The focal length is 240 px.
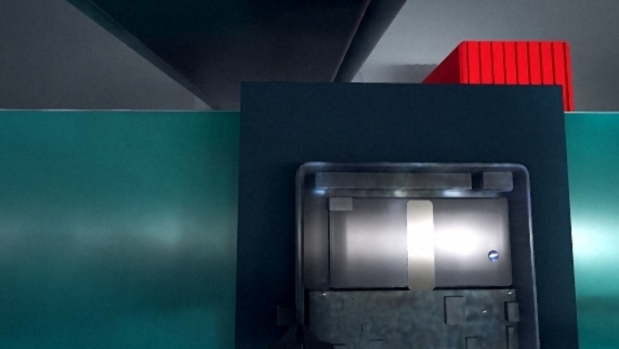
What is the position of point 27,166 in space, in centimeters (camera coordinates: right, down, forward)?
(-24.3, -0.6, 19.2)

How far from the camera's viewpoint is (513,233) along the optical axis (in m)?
0.157

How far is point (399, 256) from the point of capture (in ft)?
0.475

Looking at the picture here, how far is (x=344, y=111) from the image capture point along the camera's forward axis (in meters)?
0.171

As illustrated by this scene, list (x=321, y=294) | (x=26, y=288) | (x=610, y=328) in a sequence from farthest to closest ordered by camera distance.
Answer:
(x=610, y=328) > (x=26, y=288) > (x=321, y=294)

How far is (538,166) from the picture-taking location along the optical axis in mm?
175

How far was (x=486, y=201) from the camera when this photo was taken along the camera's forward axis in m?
0.157

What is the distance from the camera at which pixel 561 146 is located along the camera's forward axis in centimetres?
17.9

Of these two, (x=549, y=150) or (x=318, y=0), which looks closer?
(x=318, y=0)

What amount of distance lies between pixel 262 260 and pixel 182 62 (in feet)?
0.566

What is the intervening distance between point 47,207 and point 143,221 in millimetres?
83

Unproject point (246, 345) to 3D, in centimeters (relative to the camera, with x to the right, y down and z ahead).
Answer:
(-4.1, 10.9, 14.1)

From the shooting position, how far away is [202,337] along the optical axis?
180mm

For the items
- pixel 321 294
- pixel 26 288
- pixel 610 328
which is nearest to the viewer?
pixel 321 294

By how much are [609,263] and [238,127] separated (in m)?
0.333

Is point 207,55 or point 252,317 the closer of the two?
point 252,317

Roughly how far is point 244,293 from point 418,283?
10.7 cm

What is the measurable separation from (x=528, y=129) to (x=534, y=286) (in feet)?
0.332

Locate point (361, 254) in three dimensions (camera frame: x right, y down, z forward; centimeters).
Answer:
(3.0, 4.8, 14.2)

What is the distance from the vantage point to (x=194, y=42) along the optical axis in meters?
0.173

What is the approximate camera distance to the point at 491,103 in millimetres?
180

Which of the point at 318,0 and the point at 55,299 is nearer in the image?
the point at 318,0

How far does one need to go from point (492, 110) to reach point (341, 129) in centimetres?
10.3
